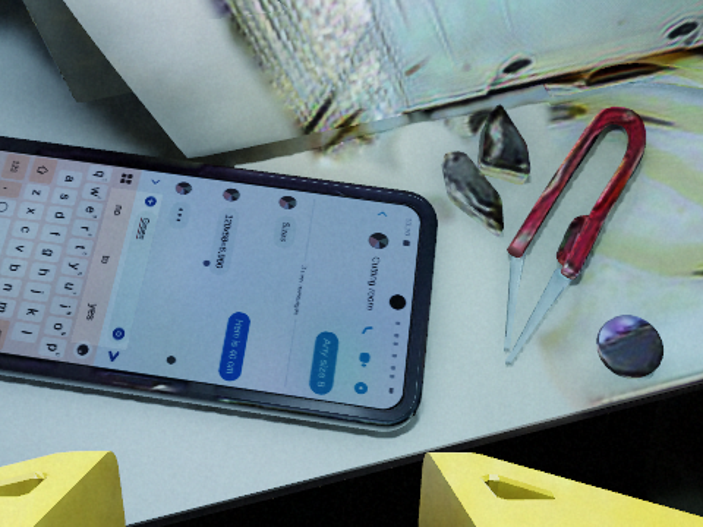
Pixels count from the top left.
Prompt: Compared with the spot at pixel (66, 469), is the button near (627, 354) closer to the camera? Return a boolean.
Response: false

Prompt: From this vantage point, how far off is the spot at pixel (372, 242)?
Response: Approximately 24.1cm.

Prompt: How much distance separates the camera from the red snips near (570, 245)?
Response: Approximately 24.9cm.

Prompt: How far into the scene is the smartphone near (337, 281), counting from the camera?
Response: I'd say 23.6cm.

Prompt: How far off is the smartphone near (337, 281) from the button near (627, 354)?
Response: ~9.5cm

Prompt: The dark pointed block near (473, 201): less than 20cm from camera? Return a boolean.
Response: false

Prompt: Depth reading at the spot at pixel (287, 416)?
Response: About 22.5cm from the camera.

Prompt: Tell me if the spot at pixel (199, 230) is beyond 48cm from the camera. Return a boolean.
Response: false

